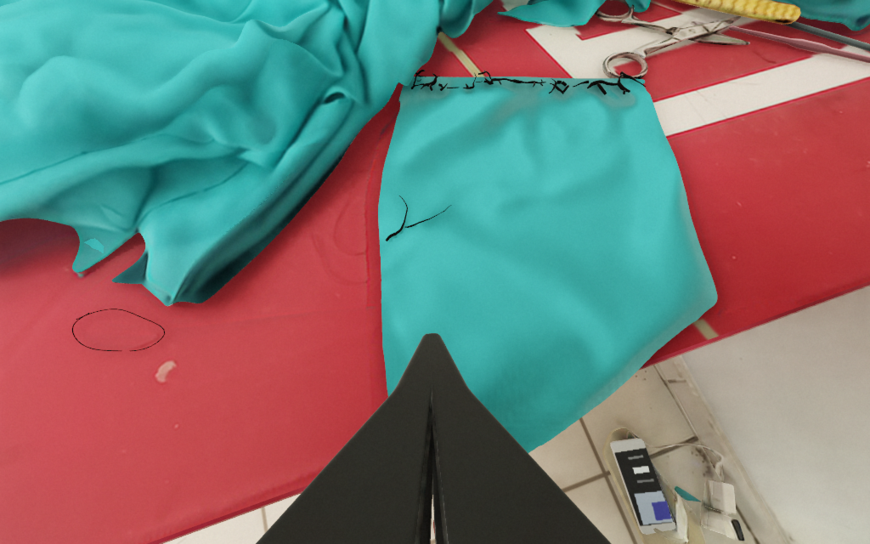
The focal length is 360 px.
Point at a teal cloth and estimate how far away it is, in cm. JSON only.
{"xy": [566, 14], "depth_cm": 21.9}
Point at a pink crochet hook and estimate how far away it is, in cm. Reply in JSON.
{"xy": [794, 42], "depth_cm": 20.3}
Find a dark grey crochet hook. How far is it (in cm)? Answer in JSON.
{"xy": [830, 36], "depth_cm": 20.6}
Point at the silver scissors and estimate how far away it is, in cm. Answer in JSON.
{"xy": [711, 36], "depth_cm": 20.9}
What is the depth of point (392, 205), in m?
0.172
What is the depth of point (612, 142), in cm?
18.4
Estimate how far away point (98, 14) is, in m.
0.164
